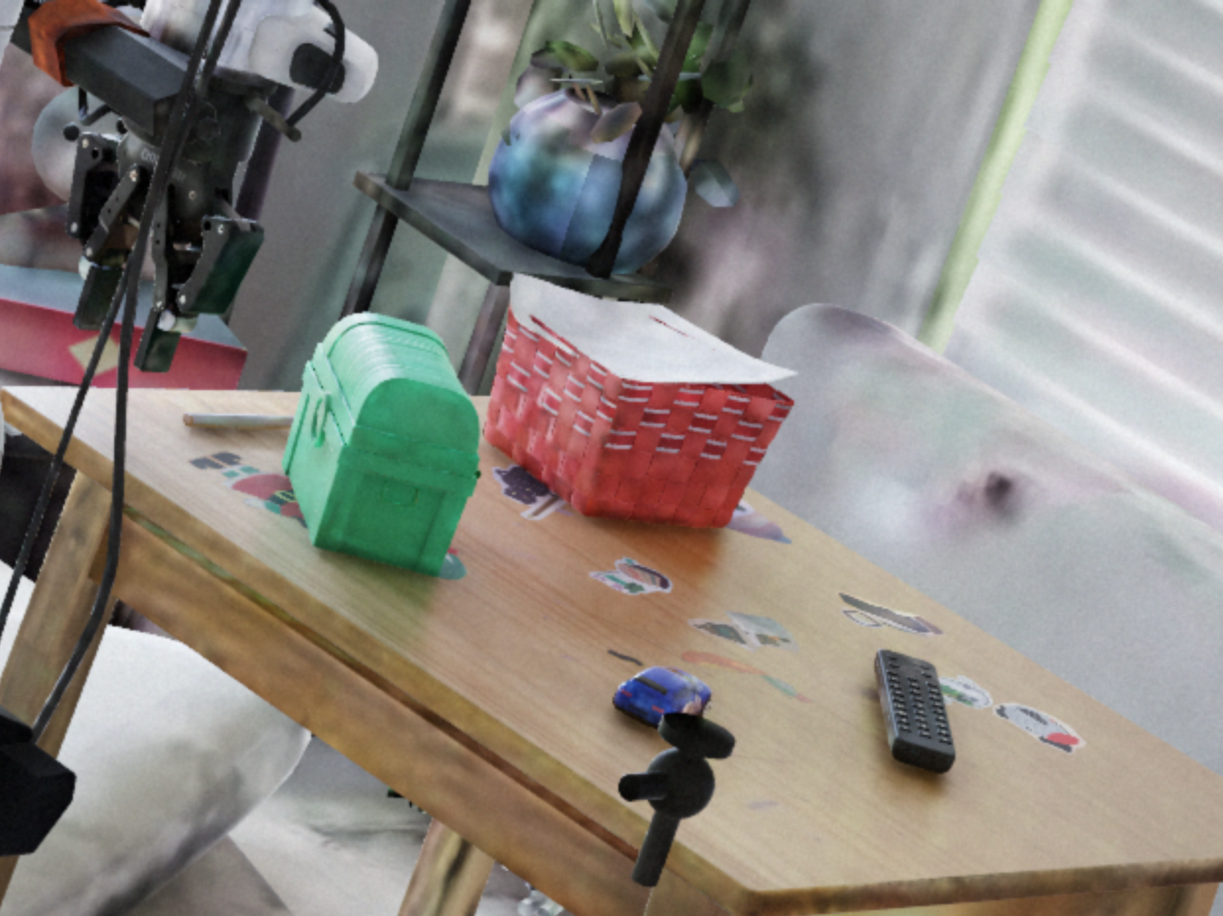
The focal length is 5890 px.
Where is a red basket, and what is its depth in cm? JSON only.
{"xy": [599, 436], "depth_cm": 335.3}
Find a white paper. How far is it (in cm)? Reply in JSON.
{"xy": [576, 314], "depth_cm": 344.3}
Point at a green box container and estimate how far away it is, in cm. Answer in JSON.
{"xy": [353, 448], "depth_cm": 313.8}
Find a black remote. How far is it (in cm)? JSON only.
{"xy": [912, 721], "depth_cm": 316.8}
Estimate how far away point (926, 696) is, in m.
3.218
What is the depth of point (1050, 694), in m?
3.347
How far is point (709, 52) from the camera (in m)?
5.024
